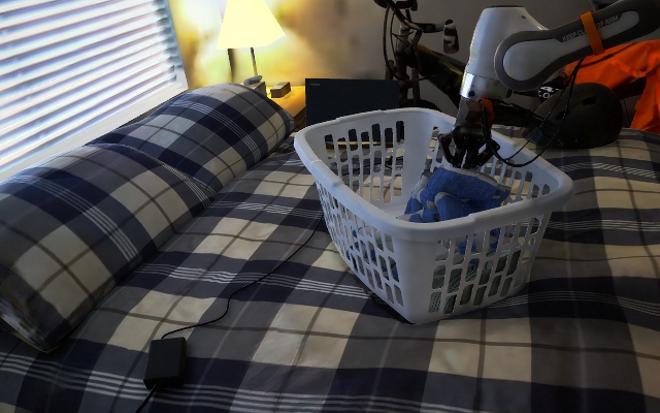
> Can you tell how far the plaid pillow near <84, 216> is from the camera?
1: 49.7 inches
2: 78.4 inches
1
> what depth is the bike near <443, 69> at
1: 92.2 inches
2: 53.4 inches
1
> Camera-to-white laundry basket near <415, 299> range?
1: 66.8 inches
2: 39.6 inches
2
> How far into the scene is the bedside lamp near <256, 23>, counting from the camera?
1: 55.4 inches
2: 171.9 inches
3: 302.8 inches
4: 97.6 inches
4
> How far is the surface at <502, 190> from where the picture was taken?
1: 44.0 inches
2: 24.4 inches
1
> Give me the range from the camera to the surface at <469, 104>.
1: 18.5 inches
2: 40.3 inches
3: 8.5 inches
2
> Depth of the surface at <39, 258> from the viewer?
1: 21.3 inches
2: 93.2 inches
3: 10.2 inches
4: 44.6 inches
4
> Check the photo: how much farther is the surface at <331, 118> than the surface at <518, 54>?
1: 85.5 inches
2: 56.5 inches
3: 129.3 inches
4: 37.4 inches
4
